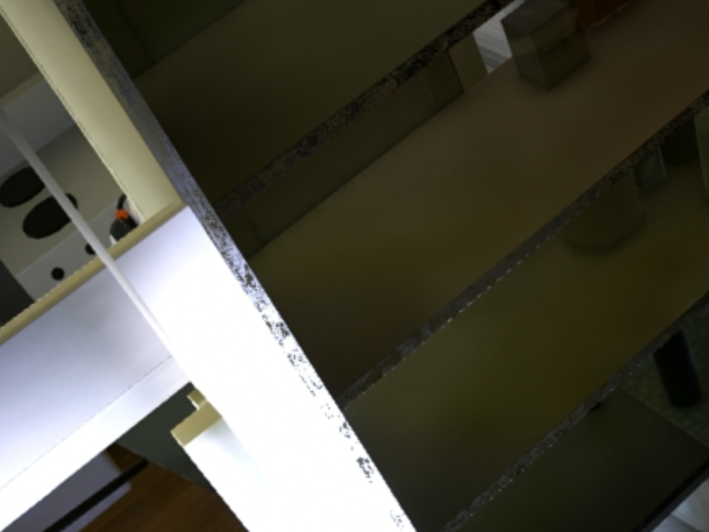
1. Give me the depth of the small greyish container seen at (558, 41). Use m.
1.48 m
2. Let me know the depth of the point at (420, 12). Use m.
1.19 m
3. Give me the difference in range between the point at (396, 243) and the point at (399, 12), the first being farther. Use m.
0.21 m
4. the depth at the point at (194, 84)? Use m.
1.26 m
5. What's the depth of the point at (668, 84) in this frame? Use m.
1.42 m
6. Give me the direct distance from the point at (668, 84) to the small greyish container seen at (558, 41). Use m.
0.15 m
7. At what distance from the camera does the point at (501, 194) appear? Use m.
1.40 m
